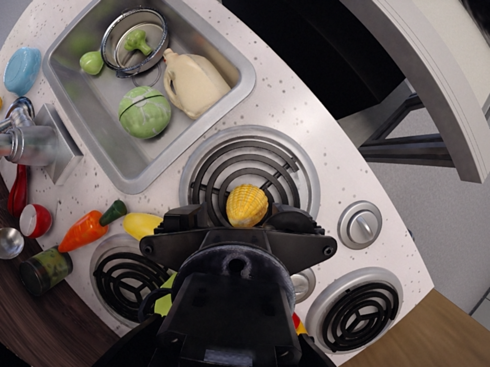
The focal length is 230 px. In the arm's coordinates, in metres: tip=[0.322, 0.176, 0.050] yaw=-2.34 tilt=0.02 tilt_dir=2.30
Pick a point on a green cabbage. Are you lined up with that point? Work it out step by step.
Green cabbage: pixel (145, 109)
Spot straight below the gripper: (240, 208)
Error right in the picture ≈ -0.102 m
Error up in the picture ≈ 0.098 m
Picture right, in the arm's axes = (cos(yaw), sin(yaw)) = (cos(-2.34), sin(-2.34)) = (-0.696, -0.718)
Picture up, in the arm's axes = (-sin(yaw), cos(yaw)) = (0.718, -0.696)
Move = error right × picture right + error up × picture up = -0.102 × (-0.696, -0.718) + 0.098 × (0.718, -0.696) = (0.141, 0.005) m
New position = tip + move = (0.322, 0.176) + (0.141, 0.005) = (0.463, 0.181) m
Distance to move = √(0.141² + 0.005²) = 0.141 m
Lined up (within 0.02 m)? 0.141 ≥ 0.02, so no
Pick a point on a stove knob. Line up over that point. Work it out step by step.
Stove knob: pixel (358, 231)
Spot straight below the gripper: (240, 208)
Error right in the picture ≈ 0.120 m
Error up in the picture ≈ -0.027 m
Picture right, in the arm's axes = (cos(yaw), sin(yaw)) = (cos(-2.34), sin(-2.34)) = (-0.696, -0.718)
Picture up, in the arm's axes = (-sin(yaw), cos(yaw)) = (0.718, -0.696)
Move = error right × picture right + error up × picture up = 0.120 × (-0.696, -0.718) + (-0.027) × (0.718, -0.696) = (-0.103, -0.067) m
New position = tip + move = (0.322, 0.176) + (-0.103, -0.067) = (0.219, 0.109) m
Distance to move = √((-0.103)² + (-0.067)²) = 0.123 m
Already lined up (within 0.02 m)? 0.123 ≥ 0.02, so no
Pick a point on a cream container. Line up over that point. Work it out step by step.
Cream container: pixel (196, 75)
Spot straight below the gripper: (240, 208)
Error right in the picture ≈ -0.051 m
Error up in the picture ≈ 0.139 m
Picture right, in the arm's axes = (cos(yaw), sin(yaw)) = (cos(-2.34), sin(-2.34)) = (-0.696, -0.718)
Picture up, in the arm's axes = (-sin(yaw), cos(yaw)) = (0.718, -0.696)
Move = error right × picture right + error up × picture up = -0.051 × (-0.696, -0.718) + 0.139 × (0.718, -0.696) = (0.135, -0.060) m
New position = tip + move = (0.322, 0.176) + (0.135, -0.060) = (0.457, 0.116) m
Distance to move = √(0.135² + (-0.060)²) = 0.148 m
Already lined up (within 0.02 m)? 0.148 ≥ 0.02, so no
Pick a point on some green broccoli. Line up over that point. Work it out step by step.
Green broccoli: pixel (138, 39)
Spot straight below the gripper: (240, 208)
Error right in the picture ≈ -0.135 m
Error up in the picture ≈ 0.206 m
Picture right, in the arm's axes = (cos(yaw), sin(yaw)) = (cos(-2.34), sin(-2.34)) = (-0.696, -0.718)
Picture up, in the arm's axes = (-sin(yaw), cos(yaw)) = (0.718, -0.696)
Move = error right × picture right + error up × picture up = -0.135 × (-0.696, -0.718) + 0.206 × (0.718, -0.696) = (0.242, -0.046) m
New position = tip + move = (0.322, 0.176) + (0.242, -0.046) = (0.564, 0.130) m
Distance to move = √(0.242² + (-0.046)²) = 0.246 m
Already lined up (within 0.02 m)? 0.246 ≥ 0.02, so no
